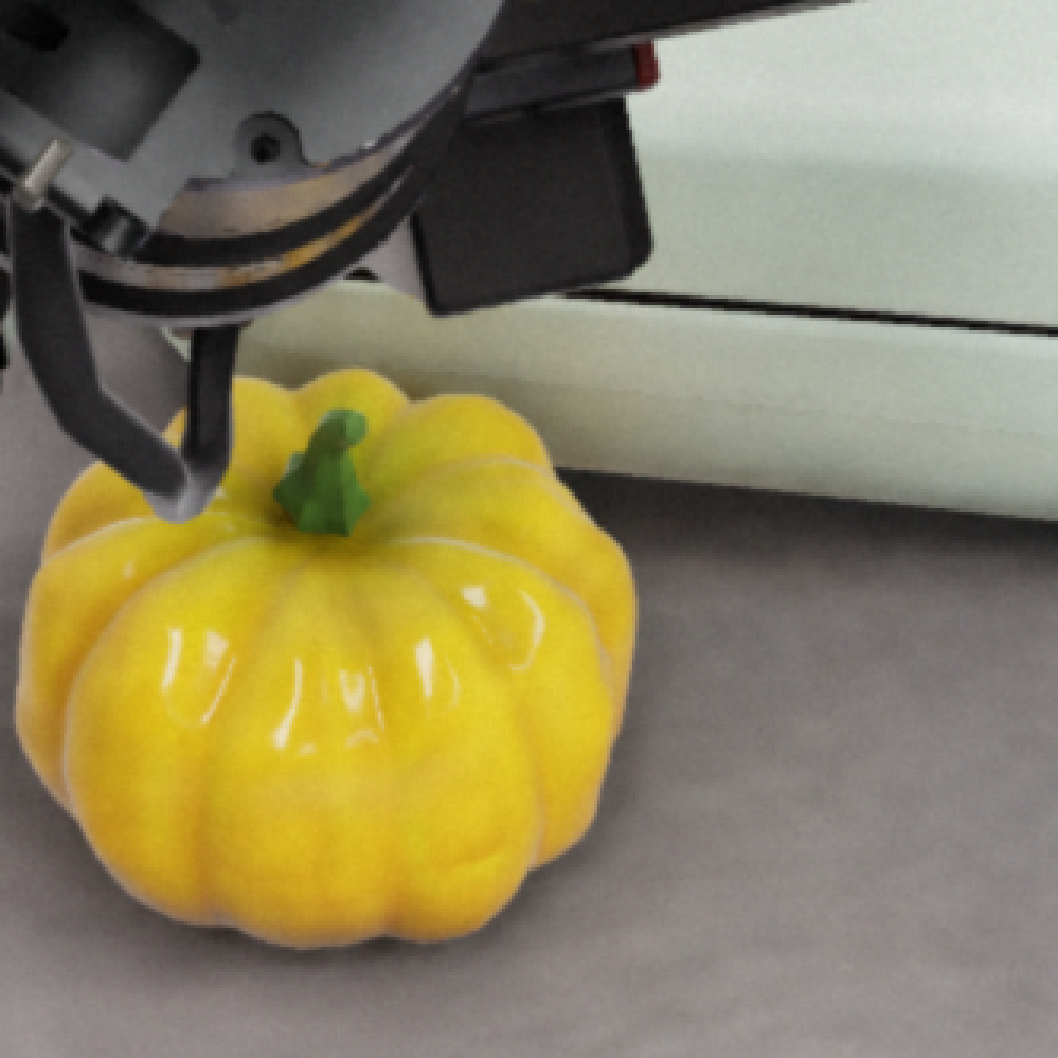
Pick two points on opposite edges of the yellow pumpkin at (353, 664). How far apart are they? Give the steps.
Real size ≈ 8.0 cm
Endpoints: (28, 592), (622, 724)
Apparent size = sqrt((622 - 28)^2 + (724 - 592)^2) = 608 px
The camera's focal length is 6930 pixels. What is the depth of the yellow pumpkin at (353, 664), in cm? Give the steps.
Depth = focal length * real size / apparent size = 6930 * 8.0 / 608 = 91.2 cm
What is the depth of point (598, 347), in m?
0.941
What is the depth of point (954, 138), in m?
0.908
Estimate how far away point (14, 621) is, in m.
0.981
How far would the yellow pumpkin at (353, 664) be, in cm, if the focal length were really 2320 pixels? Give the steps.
Depth = focal length * real size / apparent size = 2320 * 8.0 / 608 = 30.5 cm
